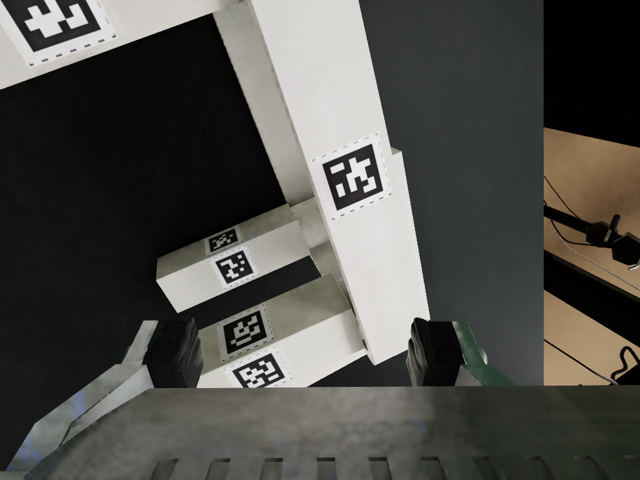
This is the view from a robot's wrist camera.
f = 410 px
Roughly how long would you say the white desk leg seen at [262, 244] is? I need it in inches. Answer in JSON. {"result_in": 4}
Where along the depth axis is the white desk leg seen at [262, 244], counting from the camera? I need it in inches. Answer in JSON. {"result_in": 11}
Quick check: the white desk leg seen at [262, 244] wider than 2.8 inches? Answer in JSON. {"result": false}
